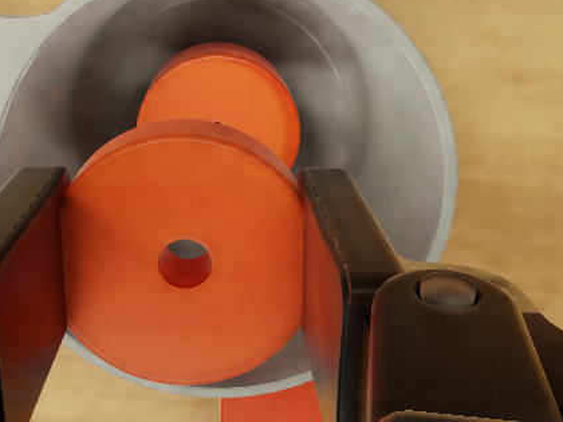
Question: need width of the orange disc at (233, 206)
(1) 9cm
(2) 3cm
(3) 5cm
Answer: 2

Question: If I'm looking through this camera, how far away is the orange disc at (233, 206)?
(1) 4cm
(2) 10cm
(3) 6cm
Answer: 2

